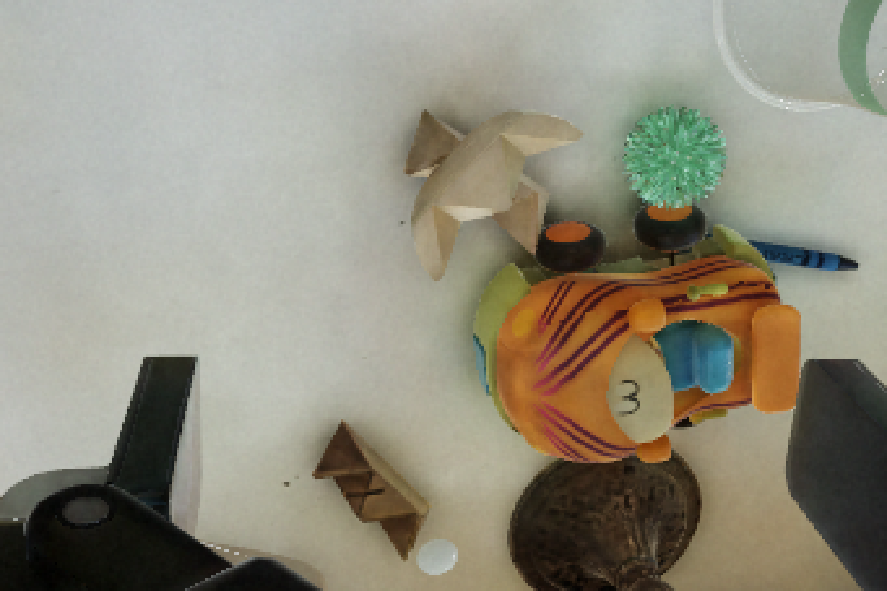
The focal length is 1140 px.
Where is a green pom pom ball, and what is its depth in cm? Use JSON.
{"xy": [682, 162], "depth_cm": 42.7}
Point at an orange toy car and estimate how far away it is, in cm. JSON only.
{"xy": [701, 342], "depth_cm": 44.1}
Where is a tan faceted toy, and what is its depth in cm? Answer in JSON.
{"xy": [503, 144], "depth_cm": 39.8}
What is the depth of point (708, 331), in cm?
44.1
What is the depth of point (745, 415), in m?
0.529
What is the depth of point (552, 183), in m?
0.457
